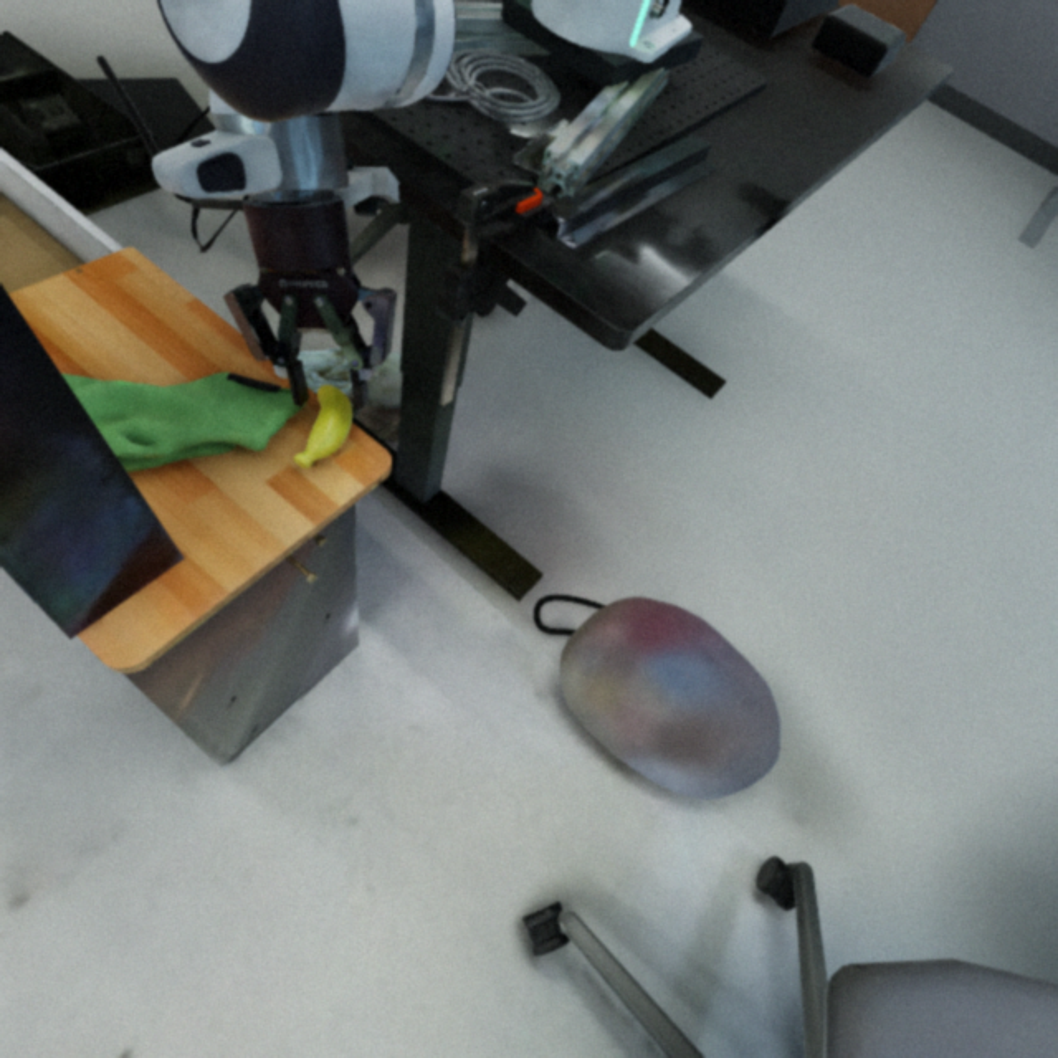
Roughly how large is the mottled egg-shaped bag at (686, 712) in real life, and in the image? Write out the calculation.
Actual size: about 46.6 cm
Opposite edges: (561, 595), (758, 780)
Size in pixels = sqrt((758 - 561)^2 + (780 - 595)^2) = 270 px
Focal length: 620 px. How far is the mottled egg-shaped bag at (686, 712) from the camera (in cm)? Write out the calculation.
Distance from the camera = focal length * actual size / size in pixels = 620 * 46.6 / 270 = 107.0 cm
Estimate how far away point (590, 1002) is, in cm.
89.4
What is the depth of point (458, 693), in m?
1.079
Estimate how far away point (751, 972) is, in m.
0.958
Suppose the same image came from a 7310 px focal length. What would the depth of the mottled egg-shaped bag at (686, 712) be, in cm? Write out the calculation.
Distance from the camera = focal length * actual size / size in pixels = 7310 * 46.6 / 270 = 1261.7 cm
